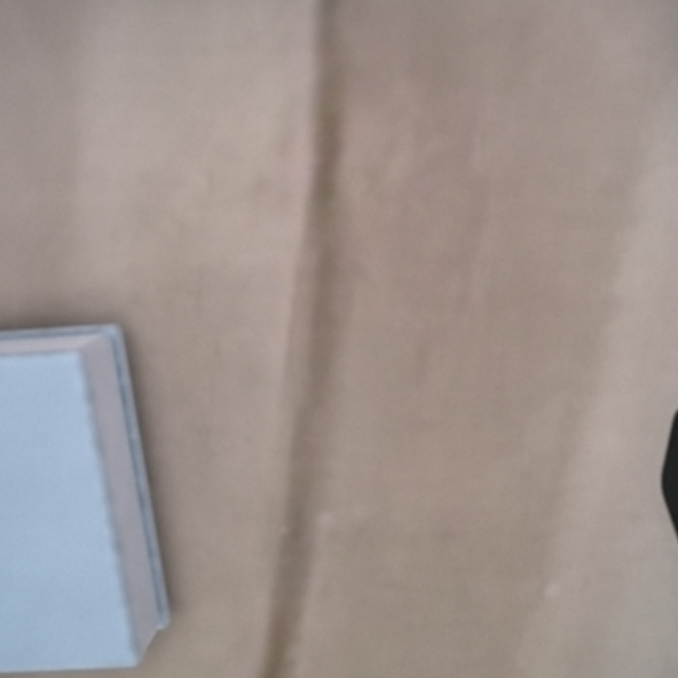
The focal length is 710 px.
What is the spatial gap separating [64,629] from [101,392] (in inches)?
1.61

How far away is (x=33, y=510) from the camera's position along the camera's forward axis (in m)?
0.113

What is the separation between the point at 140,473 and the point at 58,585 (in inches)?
0.86

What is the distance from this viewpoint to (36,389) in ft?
0.357

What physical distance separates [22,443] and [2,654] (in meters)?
0.039

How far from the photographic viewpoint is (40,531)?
0.114 meters

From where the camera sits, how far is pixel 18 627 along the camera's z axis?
0.118 meters

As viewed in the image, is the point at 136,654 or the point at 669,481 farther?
the point at 136,654

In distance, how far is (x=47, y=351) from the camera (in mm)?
108

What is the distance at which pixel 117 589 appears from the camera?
0.379 ft

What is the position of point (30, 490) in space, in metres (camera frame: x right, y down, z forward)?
(-0.048, 0.024, 0.113)

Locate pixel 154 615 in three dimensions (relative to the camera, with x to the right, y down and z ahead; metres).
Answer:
(-0.033, 0.050, 0.127)

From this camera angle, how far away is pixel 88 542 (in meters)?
0.114

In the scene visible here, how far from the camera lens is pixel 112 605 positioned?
11.6cm

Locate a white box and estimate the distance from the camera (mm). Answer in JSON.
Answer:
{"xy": [41, 405], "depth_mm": 109}

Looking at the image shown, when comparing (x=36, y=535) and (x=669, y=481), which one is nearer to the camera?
(x=669, y=481)

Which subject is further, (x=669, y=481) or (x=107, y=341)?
(x=107, y=341)
